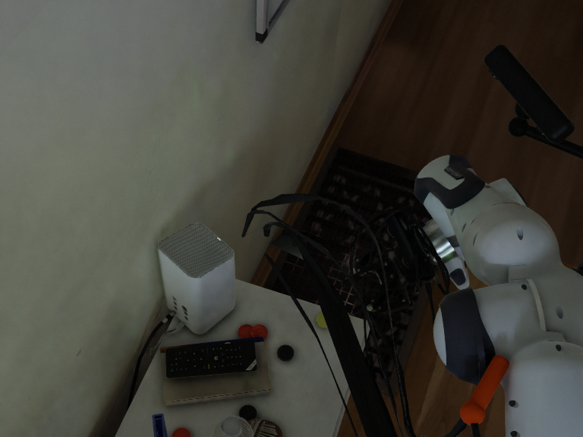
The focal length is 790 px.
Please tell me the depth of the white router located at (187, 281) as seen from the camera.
4 ft
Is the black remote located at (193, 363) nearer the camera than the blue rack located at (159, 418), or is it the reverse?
the blue rack
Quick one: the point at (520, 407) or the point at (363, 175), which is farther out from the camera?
the point at (363, 175)
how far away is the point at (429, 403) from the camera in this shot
7 ft
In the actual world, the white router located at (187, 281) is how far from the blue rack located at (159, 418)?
1 ft
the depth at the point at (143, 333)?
5 ft
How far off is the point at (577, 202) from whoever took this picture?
8 ft
